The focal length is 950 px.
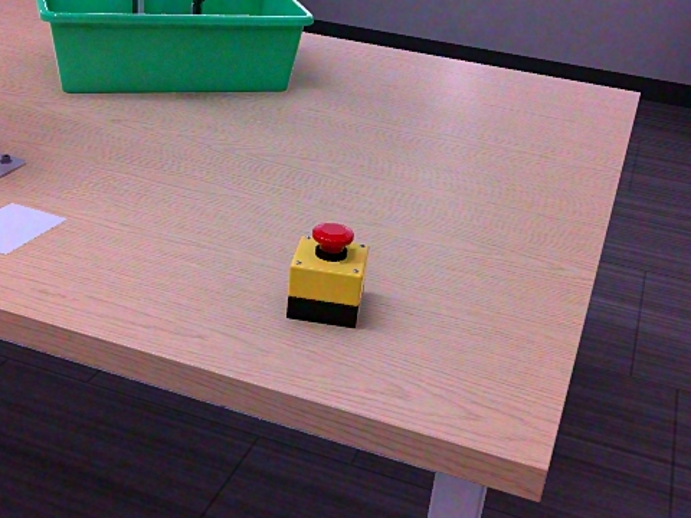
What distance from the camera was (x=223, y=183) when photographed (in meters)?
1.174

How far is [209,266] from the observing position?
979mm

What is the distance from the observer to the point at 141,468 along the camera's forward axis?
5.876ft

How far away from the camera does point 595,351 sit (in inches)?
92.07

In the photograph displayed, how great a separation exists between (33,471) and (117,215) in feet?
2.887

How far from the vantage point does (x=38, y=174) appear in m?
1.143

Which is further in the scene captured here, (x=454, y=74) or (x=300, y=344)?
(x=454, y=74)

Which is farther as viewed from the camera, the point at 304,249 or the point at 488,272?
the point at 488,272

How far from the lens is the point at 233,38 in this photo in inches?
56.67

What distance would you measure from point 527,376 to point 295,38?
0.798 meters

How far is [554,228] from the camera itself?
3.782 ft

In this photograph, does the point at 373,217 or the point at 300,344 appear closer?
the point at 300,344

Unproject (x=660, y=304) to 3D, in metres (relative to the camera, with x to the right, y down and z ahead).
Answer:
(0.849, 0.122, 2.592)

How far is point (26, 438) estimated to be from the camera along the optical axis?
1.833m

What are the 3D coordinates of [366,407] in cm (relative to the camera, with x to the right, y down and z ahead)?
(1.7, 12.4, 79.0)

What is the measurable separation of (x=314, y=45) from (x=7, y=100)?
63.3 cm

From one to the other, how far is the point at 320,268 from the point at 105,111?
2.054 ft
